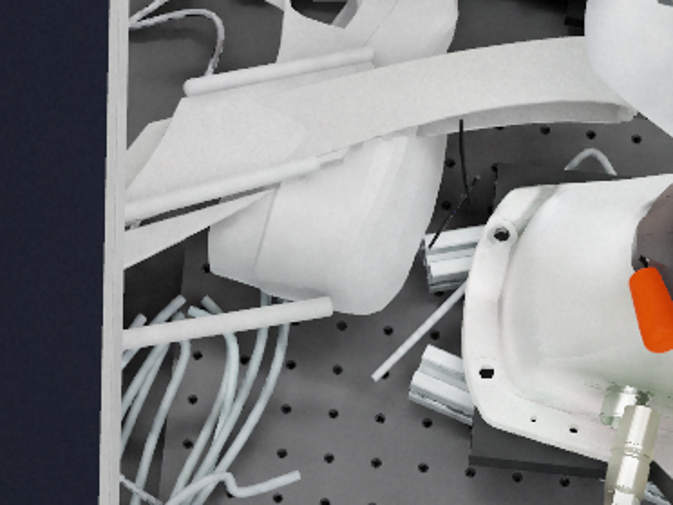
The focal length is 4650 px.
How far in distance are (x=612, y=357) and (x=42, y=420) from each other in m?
0.348

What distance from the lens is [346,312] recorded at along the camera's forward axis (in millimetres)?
2477

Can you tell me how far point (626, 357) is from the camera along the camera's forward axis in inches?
94.55

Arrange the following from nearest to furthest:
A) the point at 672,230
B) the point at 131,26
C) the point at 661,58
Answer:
the point at 661,58
the point at 672,230
the point at 131,26

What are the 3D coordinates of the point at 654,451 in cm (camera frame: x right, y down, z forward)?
(16.8, 10.5, 245.9)

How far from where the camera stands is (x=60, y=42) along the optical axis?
2271 millimetres

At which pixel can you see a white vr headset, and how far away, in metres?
(333, 140), 2.450 metres

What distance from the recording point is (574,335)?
2.412m

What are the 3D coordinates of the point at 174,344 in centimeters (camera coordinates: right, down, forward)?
(-8.8, 5.0, 252.9)

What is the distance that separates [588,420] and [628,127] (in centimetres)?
19.6

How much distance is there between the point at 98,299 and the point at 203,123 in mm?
280

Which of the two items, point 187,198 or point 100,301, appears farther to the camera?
point 187,198

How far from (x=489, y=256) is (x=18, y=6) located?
12.96 inches

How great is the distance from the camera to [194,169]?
2.445 metres

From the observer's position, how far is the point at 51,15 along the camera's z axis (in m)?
2.283

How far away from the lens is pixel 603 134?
8.442 ft

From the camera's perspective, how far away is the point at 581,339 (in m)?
2.410

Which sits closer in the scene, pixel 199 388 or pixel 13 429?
pixel 13 429
